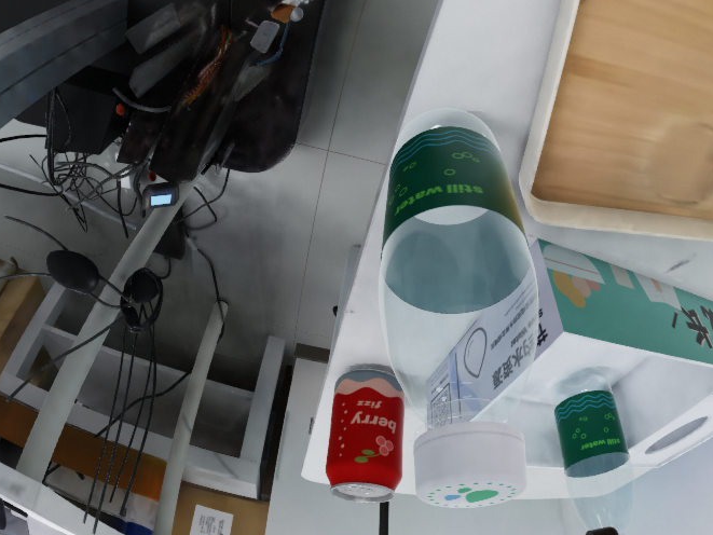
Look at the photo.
Taking depth into account, what's the distance between the wooden tray at (677, 78) and the water bottle at (608, 499)? -> 312 mm
So which is further, the point at (629, 355) or the wooden tray at (677, 78)? -> the point at (629, 355)
Depth of the point at (162, 249) from the viewer? -> 1071 mm
Does the gap between the lens and the point at (601, 36) exceed 100 mm? Return a boolean. -> true
The point at (177, 344) vs the red drink can at (372, 408): is the first one nearer the camera? Return a boolean. -> false
Looking at this photo, what's the depth of the water bottle at (608, 499)? -> 281 mm
What's the camera depth reading for the point at (240, 321)? -> 1280 mm
